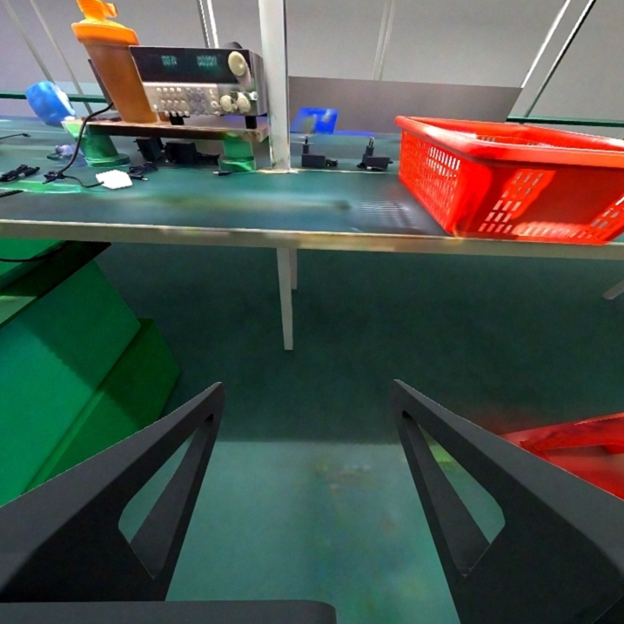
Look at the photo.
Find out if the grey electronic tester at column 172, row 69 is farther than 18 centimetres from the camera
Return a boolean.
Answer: True
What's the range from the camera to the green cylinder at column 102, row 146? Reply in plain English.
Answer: Estimated at 45.0 centimetres.
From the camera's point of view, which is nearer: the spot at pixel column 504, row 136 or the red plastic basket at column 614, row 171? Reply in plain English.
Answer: The red plastic basket at column 614, row 171 is closest.
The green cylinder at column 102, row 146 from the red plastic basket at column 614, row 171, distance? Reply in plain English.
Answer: Approximately 85.9 centimetres.
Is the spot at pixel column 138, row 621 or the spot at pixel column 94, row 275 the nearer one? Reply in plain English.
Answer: That would be the spot at pixel column 138, row 621.
